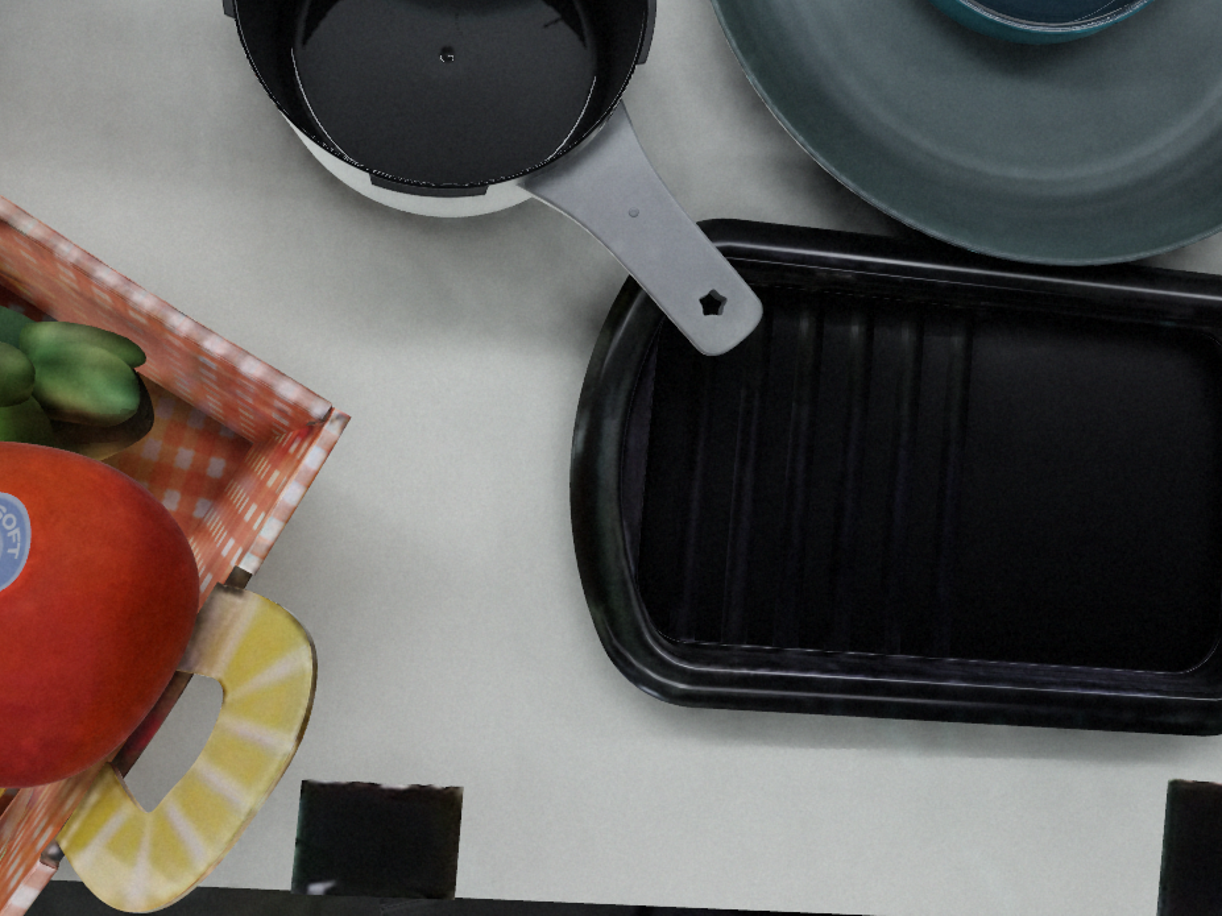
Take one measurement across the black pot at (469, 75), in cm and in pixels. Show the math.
Actual size ≈ 9.7 cm
Edge pixels: (315, 156), (648, 52)
Size in pixels = sqrt((648 - 315)^2 + (156 - 52)^2) = 349 px
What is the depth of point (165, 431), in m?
0.501
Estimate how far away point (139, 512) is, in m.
0.390
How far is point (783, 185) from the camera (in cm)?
55.3
